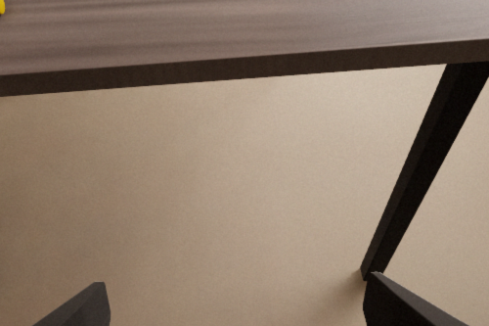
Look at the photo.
Prompt: Compared with the jaws, is the spot at pixel (4,11) on the left or the right?
(a) left
(b) right
Response: (a)

Prompt: Determine if the end effector, advanced 18 cm along its pointing direction, would still be short of the spot at pixel (4,11).
(a) Yes
(b) No
Response: (a)

Prompt: Up or down, and how much, to bring the fingers in line with the spot at pixel (4,11) in the wrist camera picture?
(a) 6.3 cm down
(b) 6.3 cm up
Response: (b)

